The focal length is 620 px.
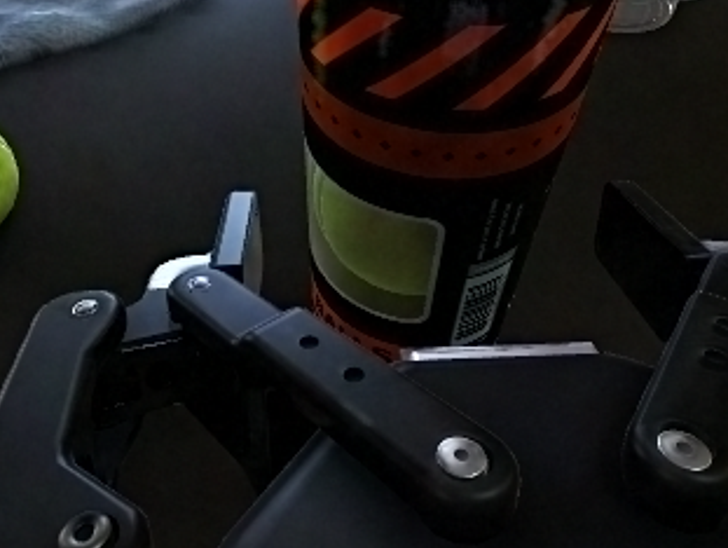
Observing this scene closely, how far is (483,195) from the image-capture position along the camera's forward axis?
0.488 ft

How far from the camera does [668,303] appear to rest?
13.3cm

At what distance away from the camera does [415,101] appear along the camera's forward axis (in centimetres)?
12.6

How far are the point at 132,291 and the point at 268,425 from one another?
221 millimetres

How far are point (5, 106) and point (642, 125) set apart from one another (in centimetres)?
39.4

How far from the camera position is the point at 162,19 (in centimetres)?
43.2

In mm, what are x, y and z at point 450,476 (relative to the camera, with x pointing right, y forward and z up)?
(9, 72, -21)

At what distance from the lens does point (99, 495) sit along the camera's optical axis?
0.245ft

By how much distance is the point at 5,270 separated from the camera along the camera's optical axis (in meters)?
0.299

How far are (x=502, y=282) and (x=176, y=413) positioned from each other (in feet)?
0.486

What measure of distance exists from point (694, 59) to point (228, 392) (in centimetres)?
42.7

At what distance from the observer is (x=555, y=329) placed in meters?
0.292

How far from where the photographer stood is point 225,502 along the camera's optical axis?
24.4cm

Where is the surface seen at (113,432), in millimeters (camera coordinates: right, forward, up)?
(-44, 112, -26)

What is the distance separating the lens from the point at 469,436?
0.252 ft

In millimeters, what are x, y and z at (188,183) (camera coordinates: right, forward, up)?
(-98, 336, 51)
